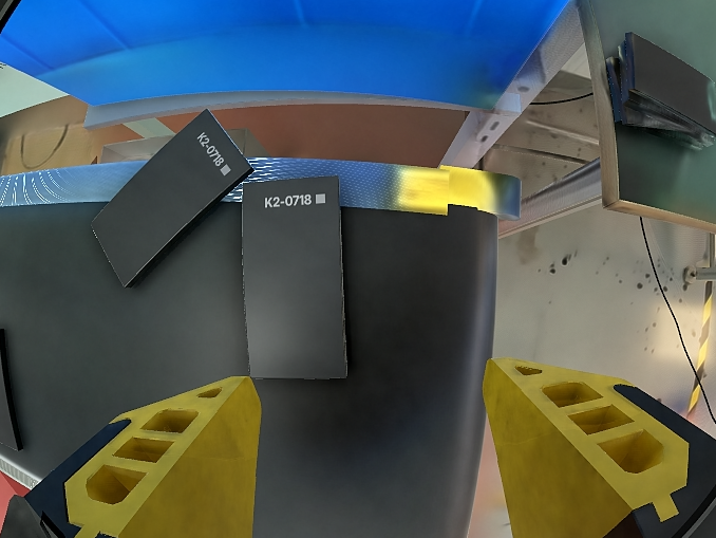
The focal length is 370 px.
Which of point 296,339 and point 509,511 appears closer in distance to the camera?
point 509,511

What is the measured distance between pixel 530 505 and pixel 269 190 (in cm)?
15.1

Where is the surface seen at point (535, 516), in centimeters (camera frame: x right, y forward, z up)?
(3.7, 5.9, -5.2)

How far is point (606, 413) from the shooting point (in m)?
0.058

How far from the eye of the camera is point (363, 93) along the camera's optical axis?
1.191ft

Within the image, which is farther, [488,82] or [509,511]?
[488,82]

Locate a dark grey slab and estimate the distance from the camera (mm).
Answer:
(647, 122), 171 mm

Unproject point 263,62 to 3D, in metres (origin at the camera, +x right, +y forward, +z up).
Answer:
(-0.092, 0.309, 0.198)

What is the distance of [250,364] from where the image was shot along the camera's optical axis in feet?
0.515

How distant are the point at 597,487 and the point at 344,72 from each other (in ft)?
1.189

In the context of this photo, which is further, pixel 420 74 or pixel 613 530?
pixel 420 74

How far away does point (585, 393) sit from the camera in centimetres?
6.7

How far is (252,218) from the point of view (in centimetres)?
15.9

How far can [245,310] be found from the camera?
158 mm

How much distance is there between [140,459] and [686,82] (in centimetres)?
32.5

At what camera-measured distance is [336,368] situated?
0.155m

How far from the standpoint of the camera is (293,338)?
15.7cm

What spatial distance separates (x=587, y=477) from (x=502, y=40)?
29.6 cm
